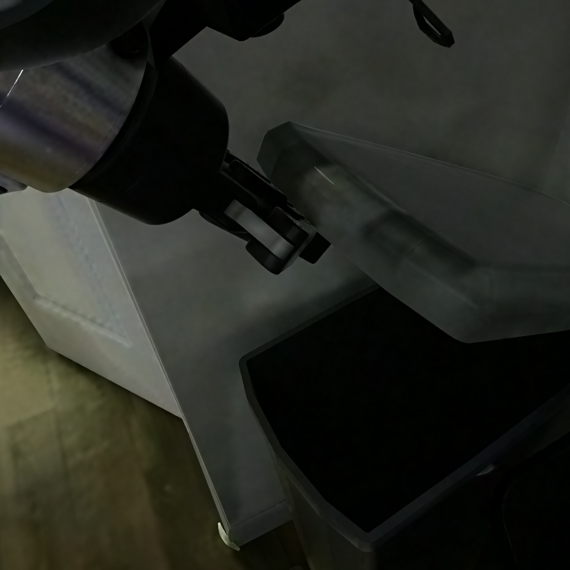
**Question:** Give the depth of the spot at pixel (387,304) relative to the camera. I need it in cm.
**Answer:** 66.3cm.

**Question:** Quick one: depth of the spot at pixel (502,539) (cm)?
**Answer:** 45.9cm.

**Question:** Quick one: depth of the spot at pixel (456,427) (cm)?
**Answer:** 101.6cm.

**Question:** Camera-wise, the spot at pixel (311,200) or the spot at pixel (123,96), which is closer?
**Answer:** The spot at pixel (123,96).

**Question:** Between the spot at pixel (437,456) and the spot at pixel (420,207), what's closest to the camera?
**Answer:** The spot at pixel (420,207).

